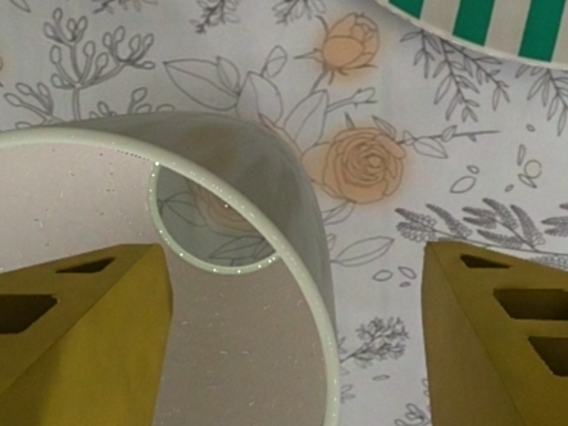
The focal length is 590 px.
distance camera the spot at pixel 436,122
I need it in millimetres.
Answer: 190
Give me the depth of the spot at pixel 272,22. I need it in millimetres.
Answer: 188
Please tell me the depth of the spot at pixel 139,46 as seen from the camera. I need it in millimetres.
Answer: 195
